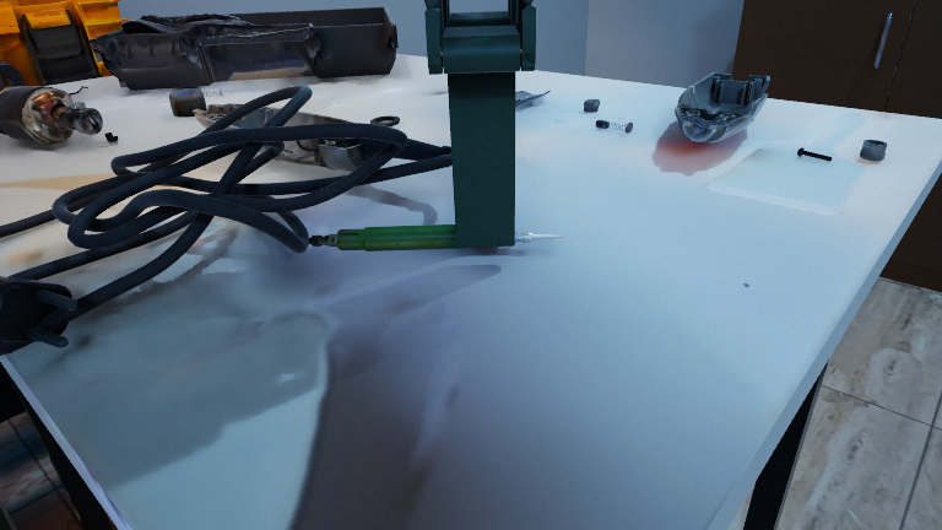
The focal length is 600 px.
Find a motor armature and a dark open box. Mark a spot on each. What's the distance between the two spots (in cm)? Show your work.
Motor armature: pixel (49, 123), depth ≈ 41.3 cm
Dark open box: pixel (358, 37), depth ≈ 59.0 cm
Gap in the image plane ≈ 22.0 cm
Depth gap = 59.0 − 41.3 = 17.7 cm
Total distance = √(gap in the image plane² + depth gap²) = √(22.0² + 17.7²) = 28.2 cm
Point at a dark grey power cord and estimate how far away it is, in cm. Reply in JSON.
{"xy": [123, 231], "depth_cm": 21.4}
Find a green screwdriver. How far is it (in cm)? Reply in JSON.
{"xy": [434, 234], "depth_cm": 25.5}
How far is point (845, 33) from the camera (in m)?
1.54
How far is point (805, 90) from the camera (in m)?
1.65
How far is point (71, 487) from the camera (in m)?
0.73
